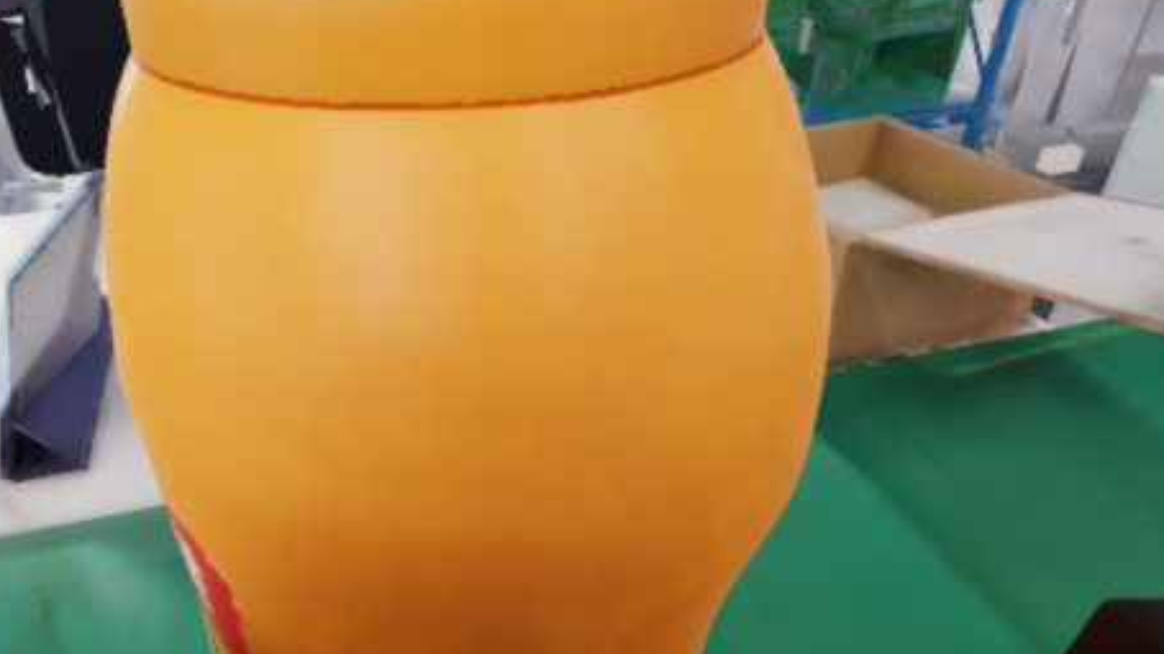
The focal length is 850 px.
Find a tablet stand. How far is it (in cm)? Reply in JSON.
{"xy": [52, 411], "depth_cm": 60.3}
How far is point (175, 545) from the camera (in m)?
0.522
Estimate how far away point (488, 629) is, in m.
0.065
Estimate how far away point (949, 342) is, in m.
0.709
